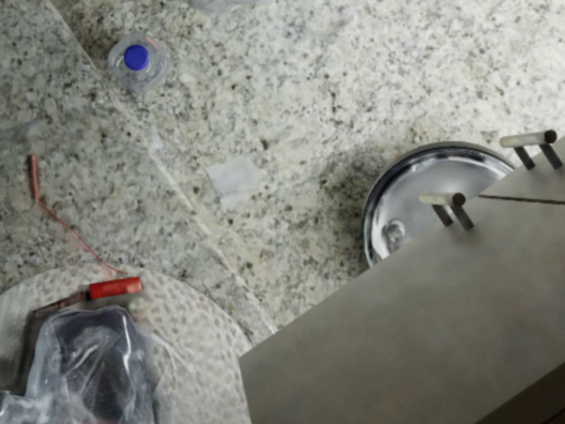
the red cylinder at (124,285) ↔ the spot at (87,319) distance - 0.06 metres
distance from camera to the red cylinder at (124,285) - 2.19 metres
camera depth of the spot at (253,5) - 2.33 metres
